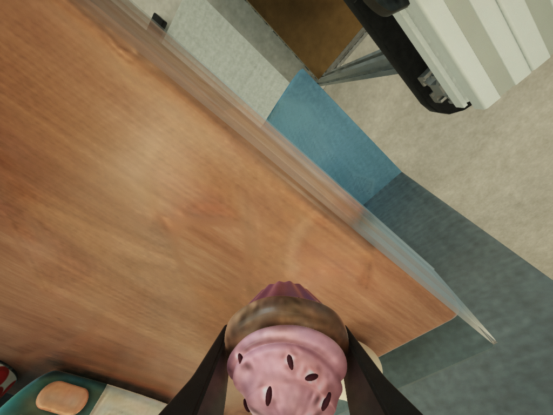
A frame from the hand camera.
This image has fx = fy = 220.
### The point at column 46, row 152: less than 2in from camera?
nope

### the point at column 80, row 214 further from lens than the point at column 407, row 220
nope

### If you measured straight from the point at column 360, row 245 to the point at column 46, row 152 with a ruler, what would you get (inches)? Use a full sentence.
Going straight from the point at column 360, row 245 to the point at column 46, row 152 covers 7.2in.

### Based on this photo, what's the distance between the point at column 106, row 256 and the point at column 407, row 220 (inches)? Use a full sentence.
The actual distance between the point at column 106, row 256 and the point at column 407, row 220 is close to 12.0in.

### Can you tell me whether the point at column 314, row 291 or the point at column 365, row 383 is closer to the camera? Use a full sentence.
In the depth comparison of the point at column 314, row 291 and the point at column 365, row 383, the closer one is the point at column 365, row 383.

